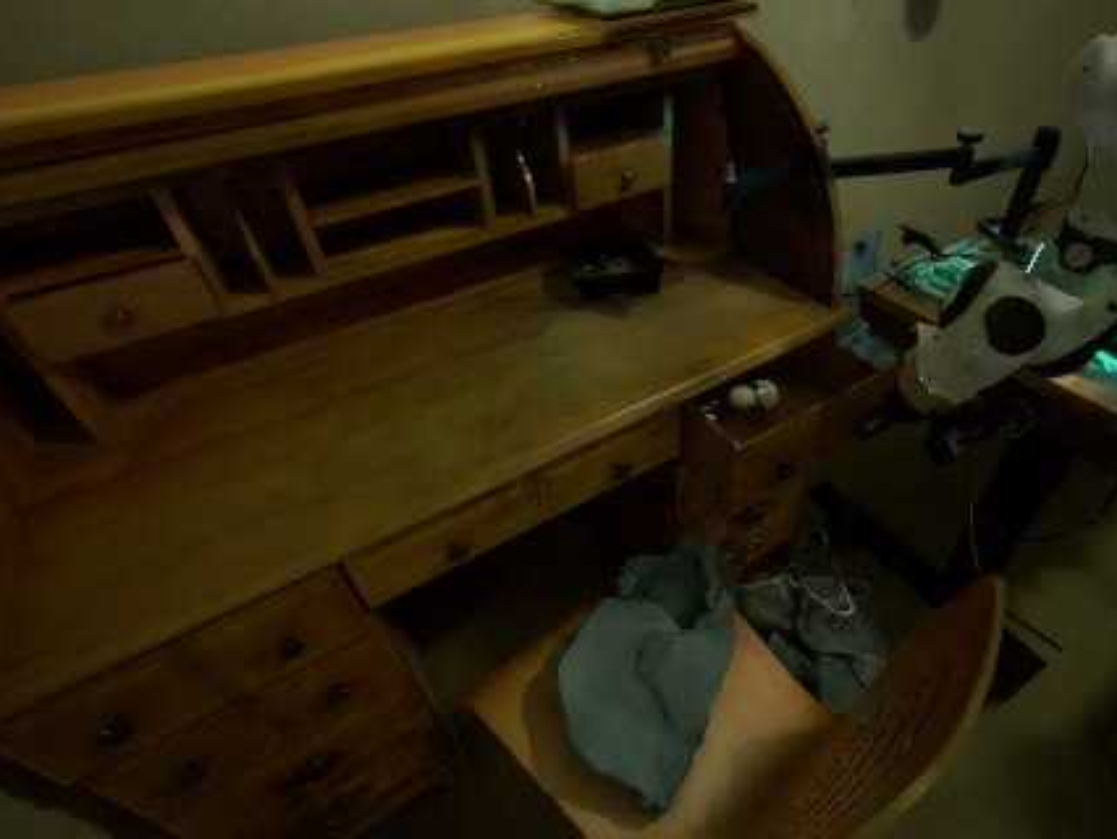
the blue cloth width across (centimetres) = 22.4
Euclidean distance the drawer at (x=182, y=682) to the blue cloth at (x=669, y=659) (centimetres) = 60.8
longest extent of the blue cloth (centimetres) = 36.9
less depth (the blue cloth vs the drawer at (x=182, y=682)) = drawer
